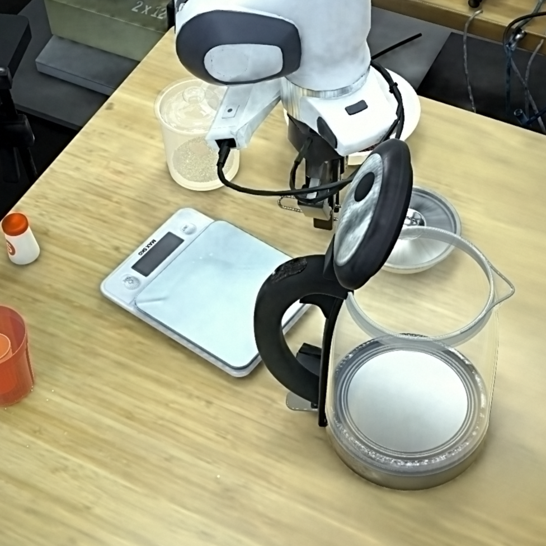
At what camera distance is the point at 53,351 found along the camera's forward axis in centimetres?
116.9

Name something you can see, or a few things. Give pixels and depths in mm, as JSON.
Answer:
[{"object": "glass kettle", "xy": [414, 337], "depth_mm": 897}, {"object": "white shaker", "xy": [18, 231], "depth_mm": 1206}, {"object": "blue grey kitchen scale", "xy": [212, 278], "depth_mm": 1188}]

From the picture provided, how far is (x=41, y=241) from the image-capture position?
4.151 feet

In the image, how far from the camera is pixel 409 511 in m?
1.042

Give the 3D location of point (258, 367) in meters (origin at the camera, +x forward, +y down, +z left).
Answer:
(1.148, 0.096, 0.015)

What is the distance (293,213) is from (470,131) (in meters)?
0.247

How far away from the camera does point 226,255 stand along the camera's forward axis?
3.959ft

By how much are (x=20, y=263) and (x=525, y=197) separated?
0.570m

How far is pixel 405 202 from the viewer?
2.728 feet

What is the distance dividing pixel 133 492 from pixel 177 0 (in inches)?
18.03

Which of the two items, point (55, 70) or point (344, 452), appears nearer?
point (344, 452)

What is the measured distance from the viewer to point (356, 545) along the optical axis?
1.022 metres

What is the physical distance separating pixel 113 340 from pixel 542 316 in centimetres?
44.7

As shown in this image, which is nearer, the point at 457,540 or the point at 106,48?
the point at 457,540

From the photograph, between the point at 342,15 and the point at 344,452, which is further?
the point at 344,452

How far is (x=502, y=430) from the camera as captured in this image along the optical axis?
1092 millimetres

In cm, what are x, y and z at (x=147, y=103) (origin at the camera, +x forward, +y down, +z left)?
(140.2, -21.1, 15.5)

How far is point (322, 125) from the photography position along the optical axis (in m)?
1.057
